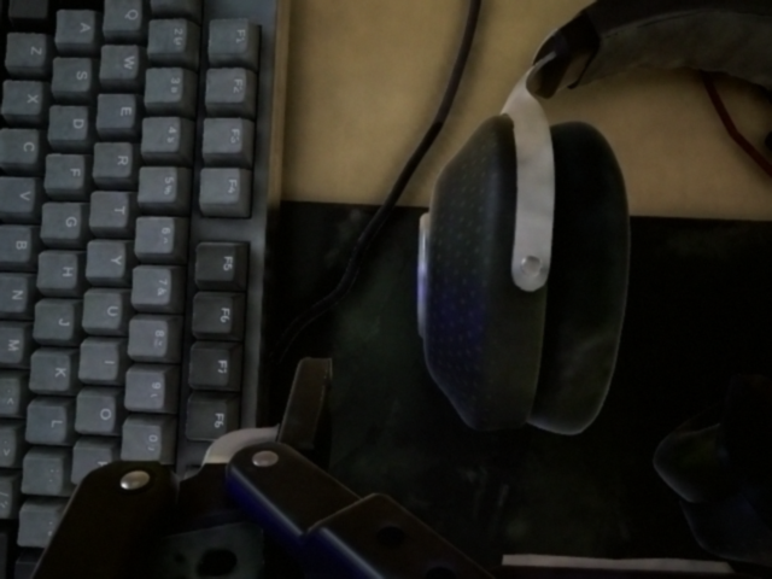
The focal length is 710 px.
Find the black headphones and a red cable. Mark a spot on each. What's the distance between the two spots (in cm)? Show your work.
Black headphones: pixel (495, 323), depth: about 20.0 cm
Red cable: pixel (726, 118), depth: about 30.2 cm
Difference in the image plane: about 14.1 cm
Depth difference = 30.2 - 20.0 = 10.2 cm
Total distance = sqrt(difference in the image plane^2 + depth difference^2) = sqrt(14.1^2 + 10.2^2) = 17.4 cm
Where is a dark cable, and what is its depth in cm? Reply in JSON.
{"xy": [408, 173], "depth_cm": 29.6}
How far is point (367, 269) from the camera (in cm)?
29.9
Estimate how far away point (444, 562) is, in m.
0.083
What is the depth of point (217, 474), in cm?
11.5
